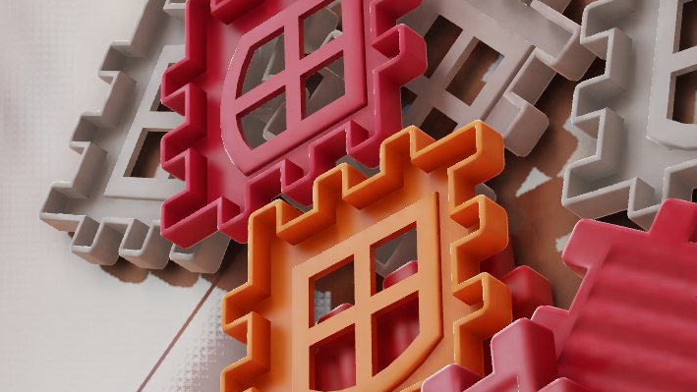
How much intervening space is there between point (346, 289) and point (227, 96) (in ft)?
0.15

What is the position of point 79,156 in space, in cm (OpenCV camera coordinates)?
(-4.8, -0.7, 57.0)

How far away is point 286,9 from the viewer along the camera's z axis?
529 millimetres

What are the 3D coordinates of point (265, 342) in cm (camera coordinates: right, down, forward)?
(-1.3, 2.3, 49.3)

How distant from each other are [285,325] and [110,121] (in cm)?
8.1

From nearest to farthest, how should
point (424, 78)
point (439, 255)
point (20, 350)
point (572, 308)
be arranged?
point (572, 308)
point (439, 255)
point (424, 78)
point (20, 350)

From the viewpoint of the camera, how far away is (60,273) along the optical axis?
557 mm

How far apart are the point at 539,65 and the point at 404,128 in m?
0.03

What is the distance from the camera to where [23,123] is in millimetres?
587

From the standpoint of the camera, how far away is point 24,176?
1.900 feet

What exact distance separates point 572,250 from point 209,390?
86 millimetres

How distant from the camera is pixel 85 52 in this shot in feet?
1.92

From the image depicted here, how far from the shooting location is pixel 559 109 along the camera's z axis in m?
0.48

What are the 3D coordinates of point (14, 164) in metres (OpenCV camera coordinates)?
(-0.061, -0.006, 0.583)

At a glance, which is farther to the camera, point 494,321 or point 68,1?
point 68,1

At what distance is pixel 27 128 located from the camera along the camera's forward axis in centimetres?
58.6

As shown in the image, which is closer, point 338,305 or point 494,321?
point 494,321

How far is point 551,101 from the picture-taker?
0.49 meters

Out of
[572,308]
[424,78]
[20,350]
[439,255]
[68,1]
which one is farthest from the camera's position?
[68,1]

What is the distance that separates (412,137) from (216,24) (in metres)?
0.07

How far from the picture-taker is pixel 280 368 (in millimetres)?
489

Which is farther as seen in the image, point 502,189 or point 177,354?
point 177,354
